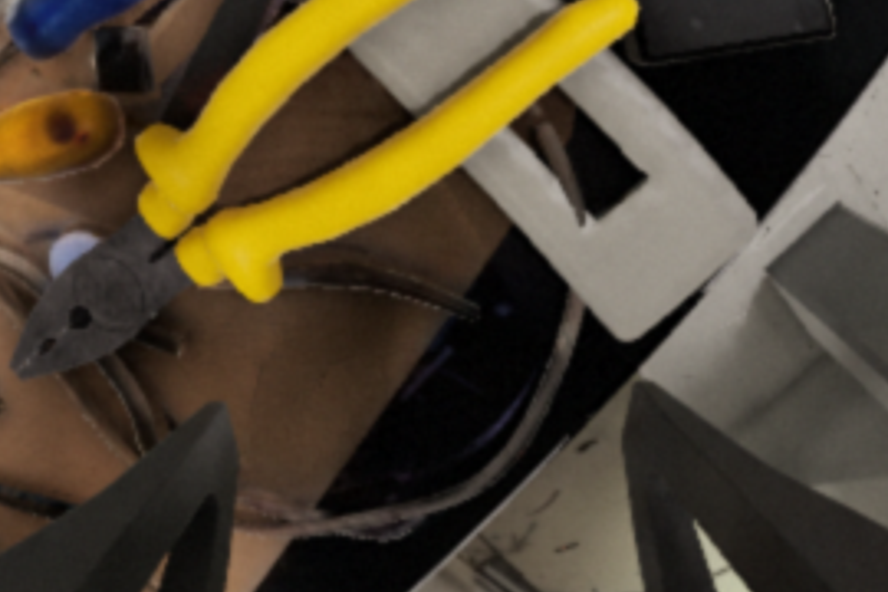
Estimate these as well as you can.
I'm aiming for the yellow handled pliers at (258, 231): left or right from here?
left
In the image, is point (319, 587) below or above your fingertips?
below
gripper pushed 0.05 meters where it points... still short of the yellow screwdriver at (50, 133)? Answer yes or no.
yes
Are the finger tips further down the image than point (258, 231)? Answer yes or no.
yes
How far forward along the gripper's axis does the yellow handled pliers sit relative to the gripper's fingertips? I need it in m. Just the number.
0.080
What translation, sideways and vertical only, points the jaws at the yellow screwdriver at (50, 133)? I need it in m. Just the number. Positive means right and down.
-0.107, -0.015
